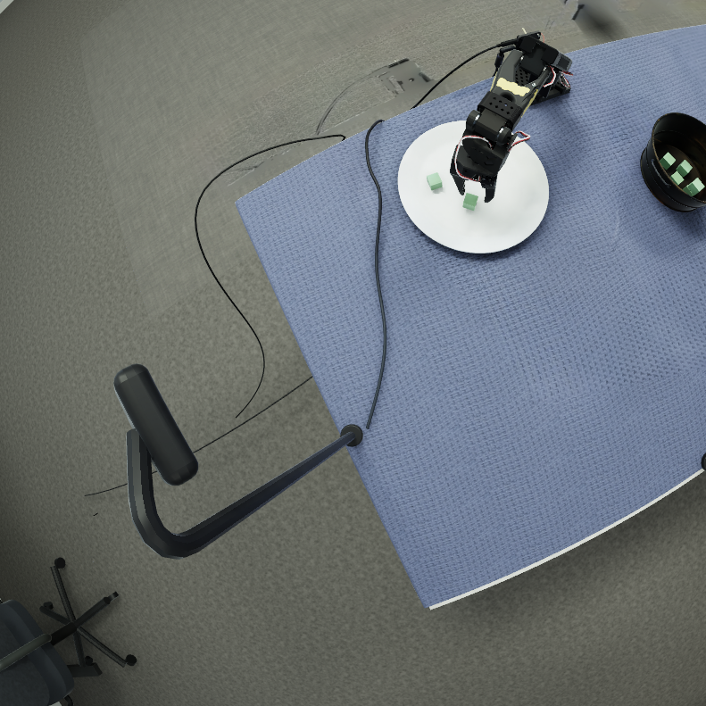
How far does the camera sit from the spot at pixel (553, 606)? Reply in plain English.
Close to 1.25 m.
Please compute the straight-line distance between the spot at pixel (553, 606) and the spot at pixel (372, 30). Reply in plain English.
Looks like 2.35 m.
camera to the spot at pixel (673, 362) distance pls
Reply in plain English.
0.59 m from the camera.
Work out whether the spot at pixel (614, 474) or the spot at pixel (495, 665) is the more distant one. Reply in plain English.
The spot at pixel (495, 665) is deeper.
